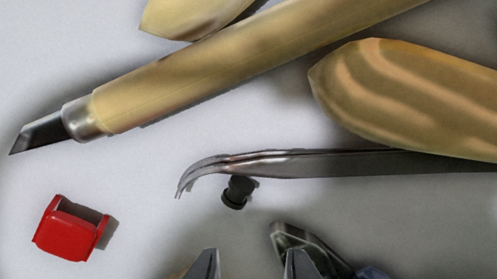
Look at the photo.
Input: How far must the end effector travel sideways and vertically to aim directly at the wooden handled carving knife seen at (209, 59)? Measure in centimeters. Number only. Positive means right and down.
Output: -0.9, -4.6
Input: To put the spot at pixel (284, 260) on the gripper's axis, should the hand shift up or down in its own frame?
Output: down
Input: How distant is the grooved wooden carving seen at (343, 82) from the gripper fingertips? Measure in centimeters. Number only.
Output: 4.9
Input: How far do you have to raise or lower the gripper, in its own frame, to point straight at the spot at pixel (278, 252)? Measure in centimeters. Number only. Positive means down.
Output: 1.8
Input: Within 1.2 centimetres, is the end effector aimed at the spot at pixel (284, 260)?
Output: No.
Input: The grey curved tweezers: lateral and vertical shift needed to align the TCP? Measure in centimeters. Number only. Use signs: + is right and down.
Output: 2.4, -1.3
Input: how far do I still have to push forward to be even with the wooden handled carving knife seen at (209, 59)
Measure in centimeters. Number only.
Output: 1.7
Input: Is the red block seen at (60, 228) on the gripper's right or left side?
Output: left
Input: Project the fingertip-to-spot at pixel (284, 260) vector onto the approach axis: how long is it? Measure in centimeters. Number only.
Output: 2.5
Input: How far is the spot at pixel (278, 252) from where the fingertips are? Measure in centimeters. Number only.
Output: 3.1
